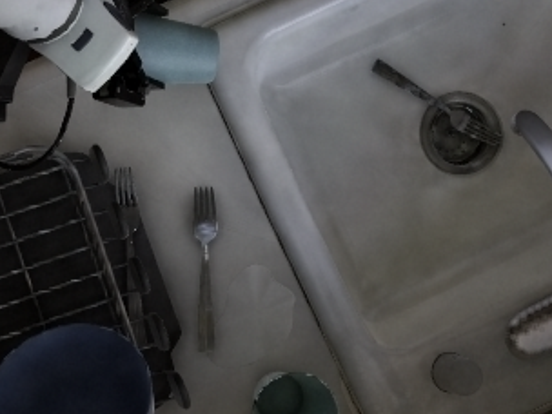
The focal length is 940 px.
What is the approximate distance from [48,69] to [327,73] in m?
0.401

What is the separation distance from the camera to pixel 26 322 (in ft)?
3.326

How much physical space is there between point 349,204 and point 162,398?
0.399 metres

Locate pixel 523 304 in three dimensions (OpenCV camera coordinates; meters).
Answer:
(0.286, 0.112, 1.105)

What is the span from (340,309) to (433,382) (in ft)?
0.450

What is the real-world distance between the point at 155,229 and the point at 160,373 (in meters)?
0.165

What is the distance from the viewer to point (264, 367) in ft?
3.507

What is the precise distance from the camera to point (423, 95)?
4.265 ft

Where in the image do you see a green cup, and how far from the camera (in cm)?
(287, 398), 106.7 cm

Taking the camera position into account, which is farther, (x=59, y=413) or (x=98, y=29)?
(x=59, y=413)

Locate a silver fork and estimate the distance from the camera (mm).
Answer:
[131, 220], 1033 mm

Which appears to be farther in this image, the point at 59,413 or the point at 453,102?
the point at 453,102

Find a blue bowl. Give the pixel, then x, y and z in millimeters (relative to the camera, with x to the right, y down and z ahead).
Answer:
[48, 396], at (-236, 196, 958)

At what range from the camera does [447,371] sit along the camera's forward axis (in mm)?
1036

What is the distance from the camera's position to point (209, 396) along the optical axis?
3.475 ft

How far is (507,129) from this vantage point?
51.98 inches

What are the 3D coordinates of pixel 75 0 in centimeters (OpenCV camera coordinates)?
(-16.5, -16.9, 75.9)

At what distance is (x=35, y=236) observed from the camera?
1.020 metres

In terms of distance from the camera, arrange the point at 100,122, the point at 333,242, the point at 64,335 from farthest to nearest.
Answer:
the point at 333,242 > the point at 100,122 > the point at 64,335

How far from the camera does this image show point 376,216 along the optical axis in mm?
1281
